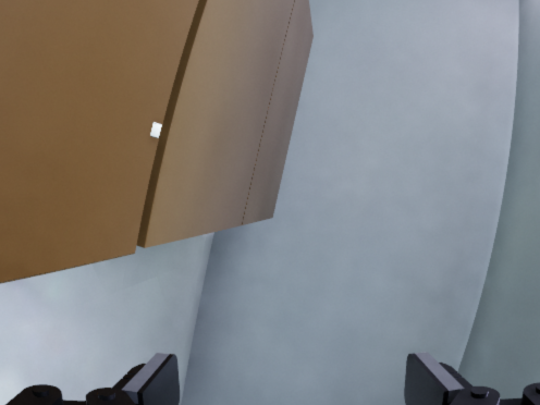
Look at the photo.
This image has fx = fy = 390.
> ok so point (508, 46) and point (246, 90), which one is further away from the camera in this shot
point (508, 46)
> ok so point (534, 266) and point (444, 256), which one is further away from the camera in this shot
point (444, 256)
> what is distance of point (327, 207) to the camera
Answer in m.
1.6 meters
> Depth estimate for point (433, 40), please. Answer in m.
1.5 meters
